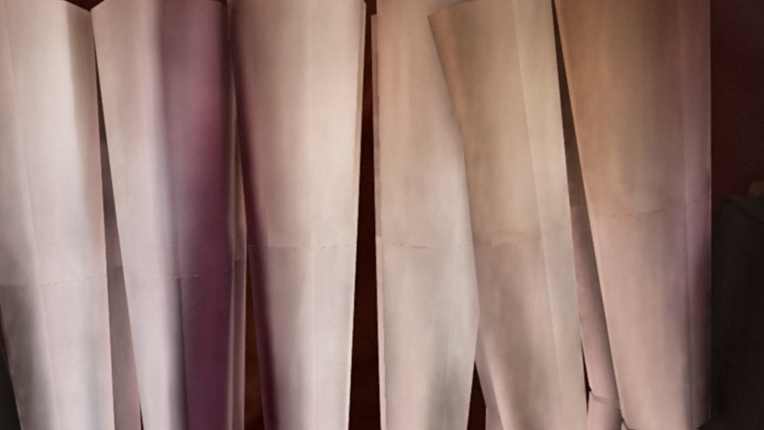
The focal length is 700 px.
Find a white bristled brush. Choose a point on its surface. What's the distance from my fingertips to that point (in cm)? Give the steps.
Where the fingertips would meet: pixel (344, 321), depth: about 6.6 cm
White bristled brush: pixel (78, 187), depth: about 5.7 cm
Ahead = object depth - fingertip depth = 5.7 - 6.6 = -0.9 cm
Right of the fingertips: about -2.2 cm
Down from the fingertips: about -1.1 cm
Straight-line distance = sqrt(ahead^2 + right^2 + down^2) = sqrt((-0.9)^2 + (-2.2)^2 + (-1.1)^2) = 2.6 cm
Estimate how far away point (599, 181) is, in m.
0.056
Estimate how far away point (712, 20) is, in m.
0.088
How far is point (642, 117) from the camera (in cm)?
5.2
